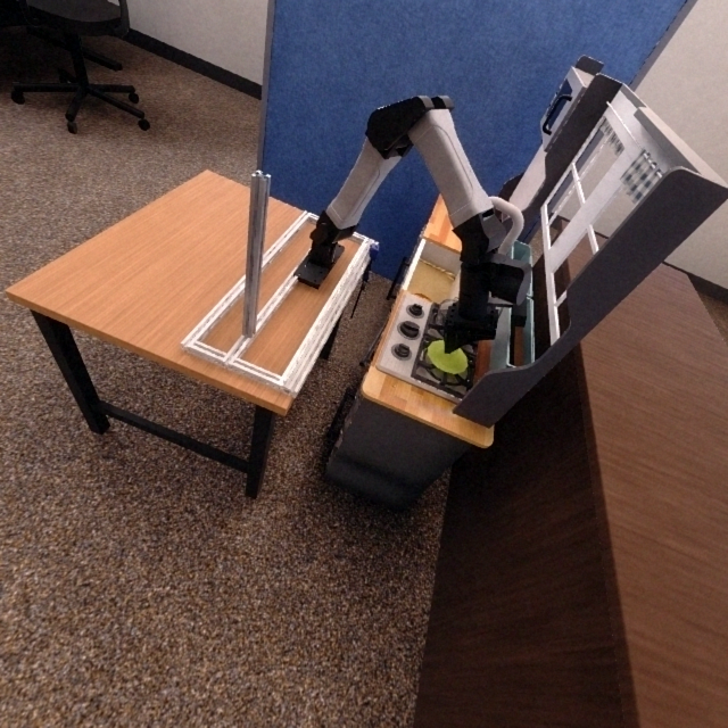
What's the distance to the spot at (419,584) from the camera position? Reply in plain English. Looks like 42.3 in.
Find the distance between the spot at (446,444) and the camera. Reply in plain English. That's 34.7 in.
What is the distance between the camera and the spot at (378,223)? Reply in plain English. Its depth is about 67.7 in.
